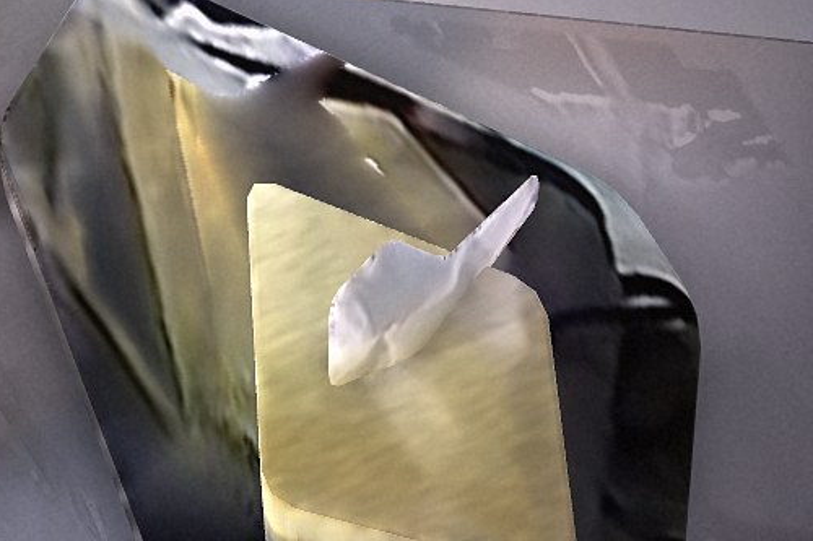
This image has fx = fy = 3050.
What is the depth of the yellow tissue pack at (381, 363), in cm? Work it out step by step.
Real span ≈ 10.5 cm
Opposite edges: (255, 370), (552, 355)
Span in pixels = sqrt((552 - 255)^2 + (370 - 355)^2) = 297 px
Distance = focal length * real span / span in pixels = 3050 * 10.5 / 297 = 107.8 cm
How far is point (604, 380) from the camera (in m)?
1.13
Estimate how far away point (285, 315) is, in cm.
108.9
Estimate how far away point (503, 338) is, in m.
1.08
